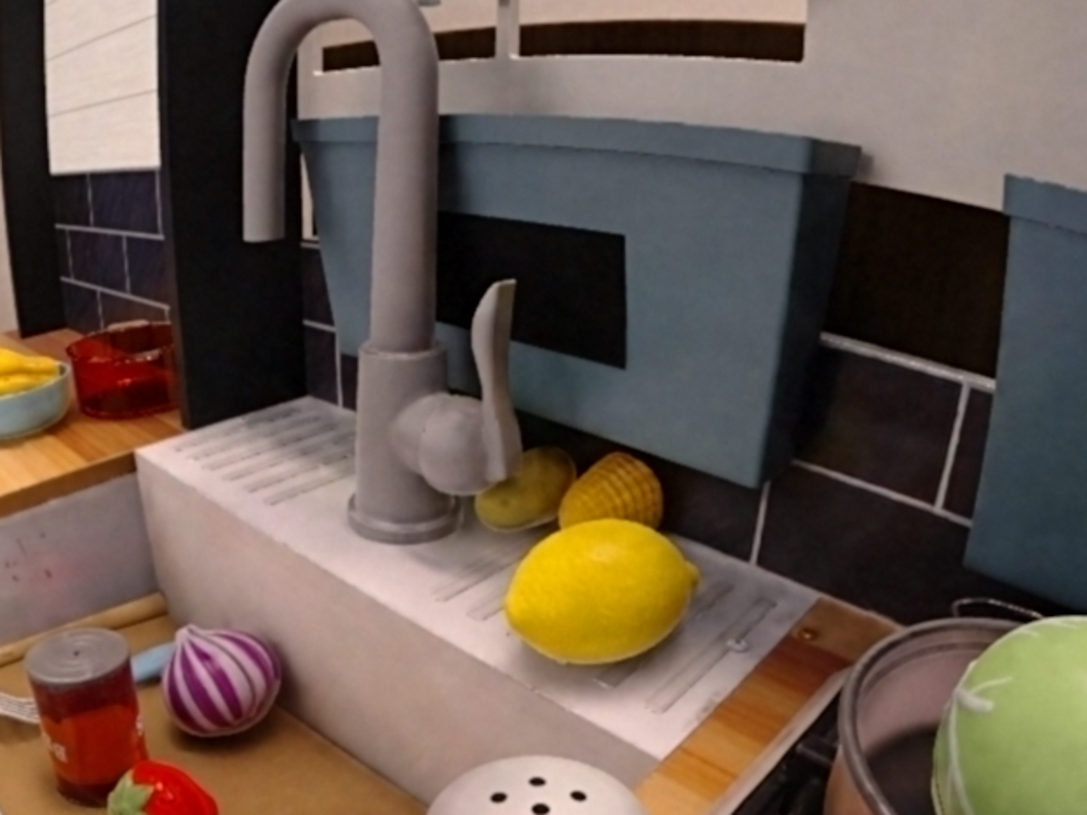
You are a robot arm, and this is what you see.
Q1. The lemon less wide than 8cm? True or false?
A1. True.

Q2. What is the Euclidean distance between the red toy fruit at 145,808 and the lemon at 587,570? Give it in centimetres. A rough figure will do.
A2. 17

Q3. Where along the depth axis is the lemon, counting from the camera? Give it in centimetres. A rough figure will do.
A3. 23

Q4. i need the depth for the grey faucet handle at 462,432
Give it in centimetres. A rough figure will do.
A4. 29

